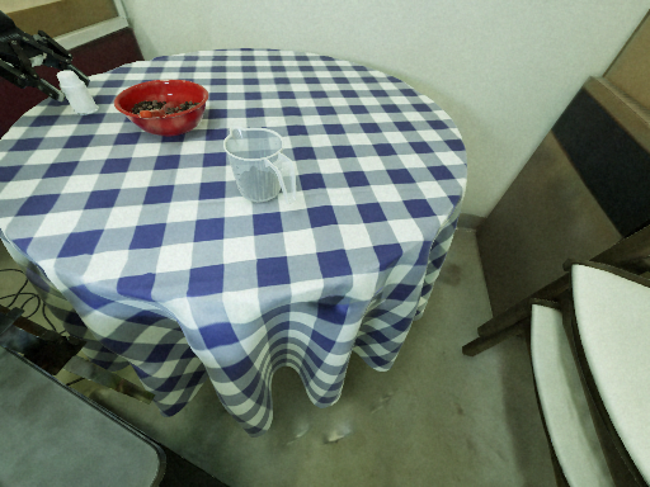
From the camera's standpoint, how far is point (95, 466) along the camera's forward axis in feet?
0.74

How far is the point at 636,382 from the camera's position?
1.537ft

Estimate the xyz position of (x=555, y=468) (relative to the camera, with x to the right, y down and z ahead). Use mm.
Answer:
(501, 490, 611)

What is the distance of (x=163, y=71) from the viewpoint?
2.430 ft

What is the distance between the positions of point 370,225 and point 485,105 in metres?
0.94

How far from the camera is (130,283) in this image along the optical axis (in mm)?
335

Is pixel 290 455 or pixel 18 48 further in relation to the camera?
pixel 290 455

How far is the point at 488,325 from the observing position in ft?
2.97

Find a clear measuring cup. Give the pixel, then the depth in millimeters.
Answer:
[260, 170], 387 millimeters

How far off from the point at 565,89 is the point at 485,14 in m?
0.38

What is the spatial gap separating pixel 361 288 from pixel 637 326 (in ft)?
1.91

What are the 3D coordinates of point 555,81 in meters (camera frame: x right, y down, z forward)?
(0.773, -0.543, 0.942)

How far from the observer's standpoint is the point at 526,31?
86.3cm

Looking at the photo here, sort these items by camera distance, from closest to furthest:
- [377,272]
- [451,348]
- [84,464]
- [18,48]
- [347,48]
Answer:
1. [84,464]
2. [377,272]
3. [18,48]
4. [347,48]
5. [451,348]

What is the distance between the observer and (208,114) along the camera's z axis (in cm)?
60.9

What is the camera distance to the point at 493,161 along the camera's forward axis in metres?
1.19

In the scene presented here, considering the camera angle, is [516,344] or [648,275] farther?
[516,344]

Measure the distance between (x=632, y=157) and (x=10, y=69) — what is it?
4.348 ft

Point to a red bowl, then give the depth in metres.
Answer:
(165,93), 0.587 metres
